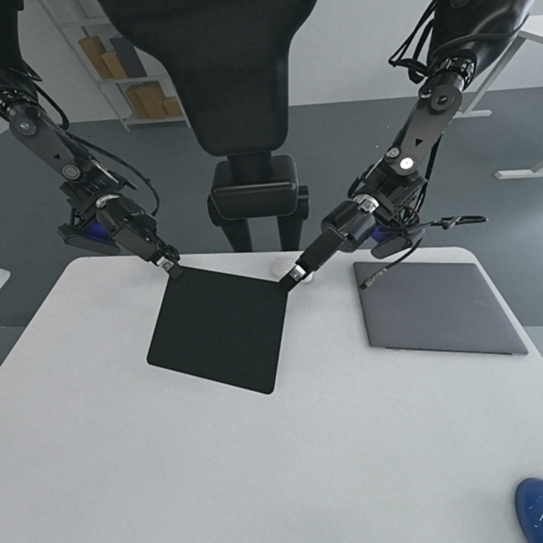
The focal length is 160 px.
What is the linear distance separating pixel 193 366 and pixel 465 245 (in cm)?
201.5

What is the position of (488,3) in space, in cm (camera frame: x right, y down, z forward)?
(28.7, -35.4, 21.5)

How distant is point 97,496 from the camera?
280mm

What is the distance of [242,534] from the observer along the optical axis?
25.3cm

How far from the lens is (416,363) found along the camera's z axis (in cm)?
34.1

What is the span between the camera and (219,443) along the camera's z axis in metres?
0.302

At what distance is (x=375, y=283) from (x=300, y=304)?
19.3 cm

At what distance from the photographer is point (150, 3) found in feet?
0.671

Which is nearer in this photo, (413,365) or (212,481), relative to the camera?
(212,481)

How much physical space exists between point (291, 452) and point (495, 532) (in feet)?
1.001

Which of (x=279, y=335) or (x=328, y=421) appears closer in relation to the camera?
(x=279, y=335)

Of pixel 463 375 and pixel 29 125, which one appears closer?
pixel 29 125

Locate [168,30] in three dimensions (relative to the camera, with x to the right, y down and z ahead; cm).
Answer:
(-14.1, -33.1, 22.4)

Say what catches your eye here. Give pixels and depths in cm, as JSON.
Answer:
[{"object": "gray notebook", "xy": [463, 314], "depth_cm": 36.3}]

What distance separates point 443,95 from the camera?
22.5 centimetres

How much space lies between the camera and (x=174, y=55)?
24.9 cm

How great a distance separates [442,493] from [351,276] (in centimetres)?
38.7

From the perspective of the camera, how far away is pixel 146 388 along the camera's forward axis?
0.349 metres
